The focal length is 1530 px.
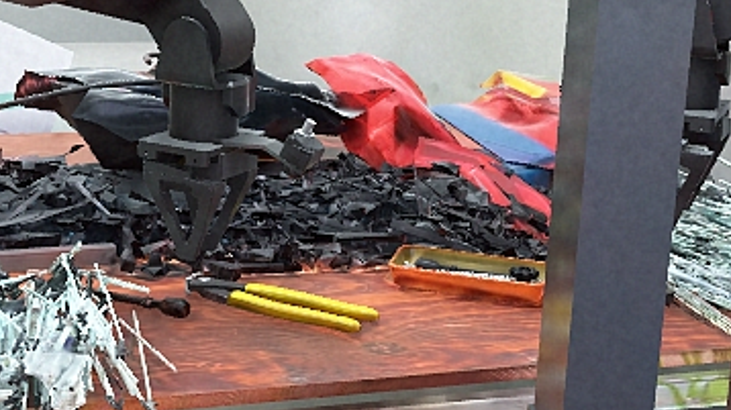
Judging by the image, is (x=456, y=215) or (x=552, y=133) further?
(x=552, y=133)

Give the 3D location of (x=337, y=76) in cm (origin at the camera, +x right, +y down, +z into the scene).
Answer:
(-3.0, -14.2, 168.7)

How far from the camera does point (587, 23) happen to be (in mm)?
674

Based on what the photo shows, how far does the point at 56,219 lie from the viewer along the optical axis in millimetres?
1406

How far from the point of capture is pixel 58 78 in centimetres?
157.1

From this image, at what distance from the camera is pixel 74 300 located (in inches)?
42.05

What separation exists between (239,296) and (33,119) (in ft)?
3.870

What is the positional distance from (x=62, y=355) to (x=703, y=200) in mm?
695

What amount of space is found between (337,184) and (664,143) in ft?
2.793

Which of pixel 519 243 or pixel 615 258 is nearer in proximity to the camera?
pixel 615 258

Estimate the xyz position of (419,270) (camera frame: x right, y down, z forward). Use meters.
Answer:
(0.047, 0.057, 1.355)

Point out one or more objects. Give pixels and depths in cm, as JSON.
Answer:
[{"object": "crumpled black bag", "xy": [123, 109], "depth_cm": 145.9}, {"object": "red bag", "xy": [376, 141], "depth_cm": 165.0}]

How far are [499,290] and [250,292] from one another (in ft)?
0.713

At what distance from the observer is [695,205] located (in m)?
1.465

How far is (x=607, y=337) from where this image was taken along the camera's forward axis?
68.7 centimetres

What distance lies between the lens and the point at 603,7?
65.0 centimetres

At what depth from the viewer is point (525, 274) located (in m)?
1.368

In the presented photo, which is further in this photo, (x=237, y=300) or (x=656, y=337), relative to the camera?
(x=237, y=300)
